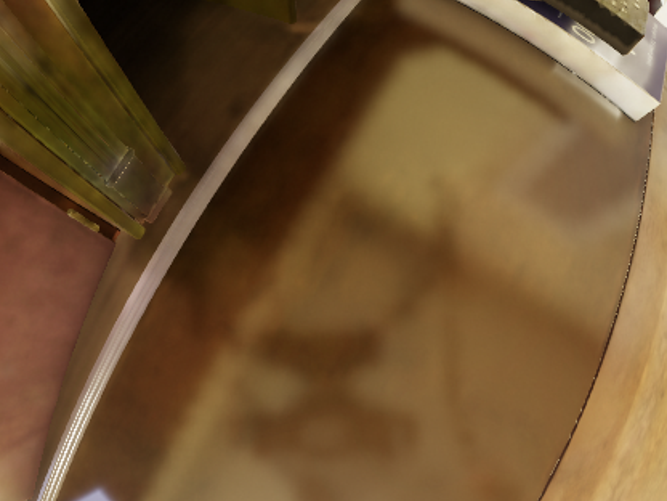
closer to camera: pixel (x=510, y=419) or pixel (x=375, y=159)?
pixel (x=510, y=419)

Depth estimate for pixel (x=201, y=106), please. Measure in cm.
20.6

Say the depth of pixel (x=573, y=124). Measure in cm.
21.7

